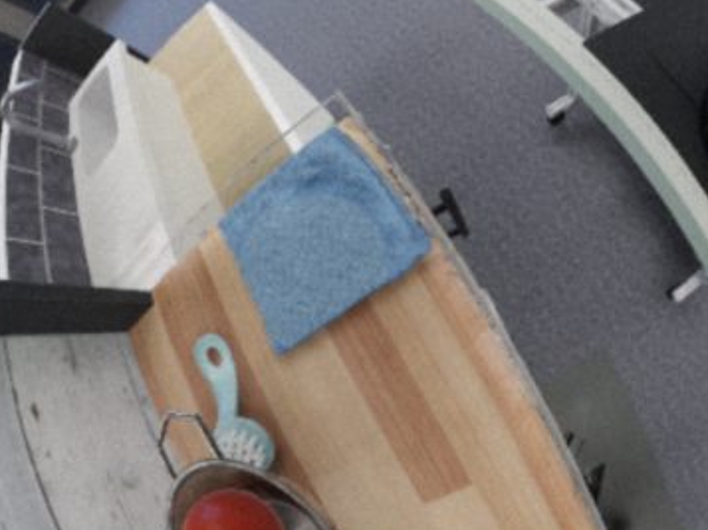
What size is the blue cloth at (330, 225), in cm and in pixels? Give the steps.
Actual size ≈ 10.7 cm
Opposite edges: (247, 285), (391, 182)
Size in pixels = √((391 - 247)² + (285 - 182)²) = 177 px
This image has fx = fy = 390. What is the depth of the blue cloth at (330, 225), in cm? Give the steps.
Depth = focal length · actual size / size in pixels = 390 · 10.7 / 177 = 23.6 cm
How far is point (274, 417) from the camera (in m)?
0.232
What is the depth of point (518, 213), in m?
0.738
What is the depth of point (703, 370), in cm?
57.4
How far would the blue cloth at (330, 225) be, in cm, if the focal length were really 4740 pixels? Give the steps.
Depth = focal length · actual size / size in pixels = 4740 · 10.7 / 177 = 286.5 cm
